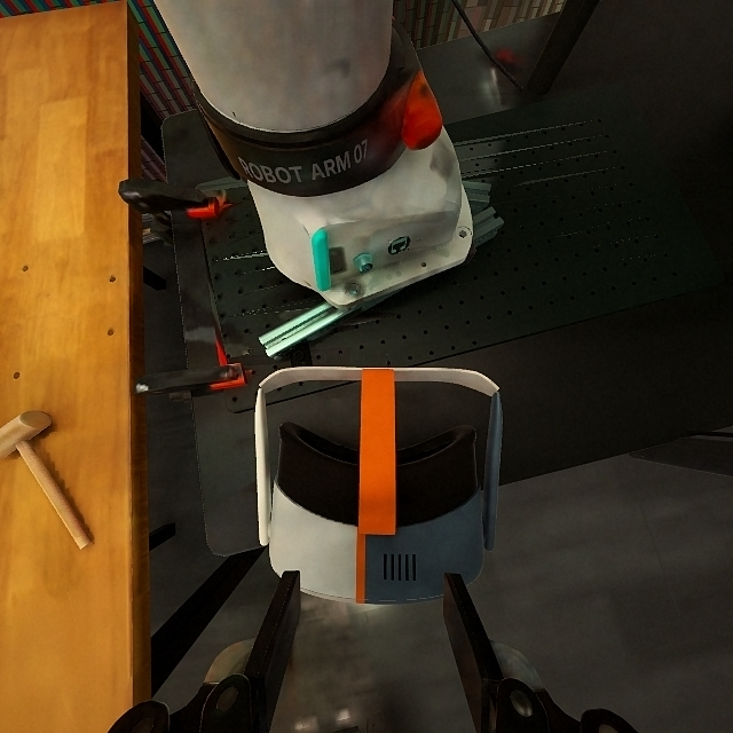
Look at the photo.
Q1. Checking: how far is point x=396, y=152 from my camera right now? Roughly is fine. Don't use digits.
A1. Sixteen centimetres.

Q2. How far away from the viewer does the wooden mallet located at x=26, y=425 sit? Roughly is fine. Don't use digits.
A2. Thirty centimetres.

Q3. Is point x=325, y=482 further back in the scene than point x=239, y=103? Yes or no?
A3. Yes.

Q4. Depth order question: does point x=302, y=564 come after point x=593, y=710 going away from the camera? Yes or no?
A4. Yes.

